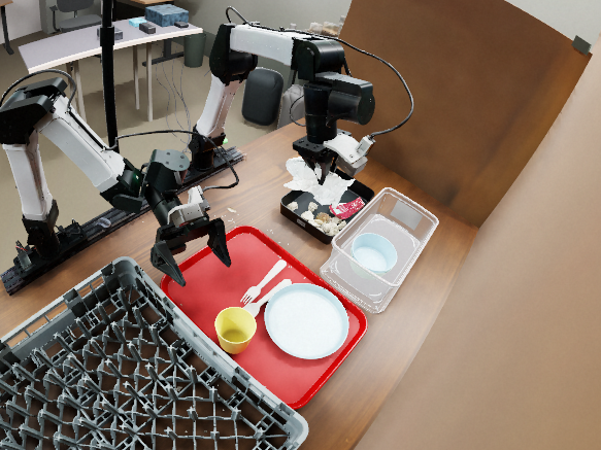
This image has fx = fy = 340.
Estimate how far from the lens the white paper napkin at (303, 176) is. Measure in centimeters. Answer: Looks like 68.1cm.
Between the spot at pixel (352, 337) and the light blue empty bowl at (374, 245), which is nearer the lens? Answer: The nearer one is the spot at pixel (352, 337).
If I'm looking through this camera, how far away is the clear plastic bin at (406, 231) in centimeters? Answer: The clear plastic bin at (406, 231) sits about 99.9cm away.
Checking: how far is the light blue plate at (319, 325) from my camera right now in centimeters? Answer: It's about 73.6cm away.
Compared with the yellow cup at (238, 337), is the spot at pixel (567, 336) farther from the camera? Answer: No
